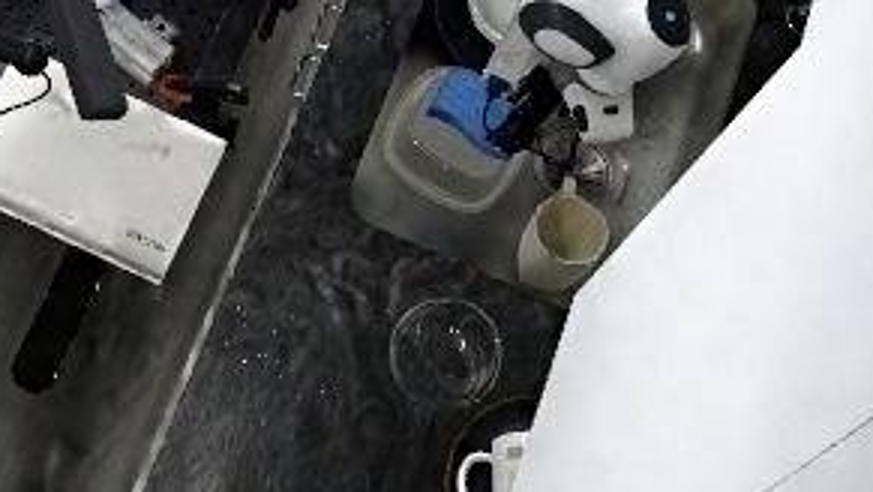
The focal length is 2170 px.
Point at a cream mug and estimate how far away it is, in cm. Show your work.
Location: (559, 256)
Edge pixels: (524, 281), (593, 205)
Size in pixels = √((593 - 524)² + (281 - 205)²) = 103 px
True size ≈ 12.5 cm
Depth = focal length × true size / size in pixels = 2170 × 12.5 / 103 = 263.3 cm
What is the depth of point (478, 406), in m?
2.428
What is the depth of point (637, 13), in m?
2.326
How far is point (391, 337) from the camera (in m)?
2.447
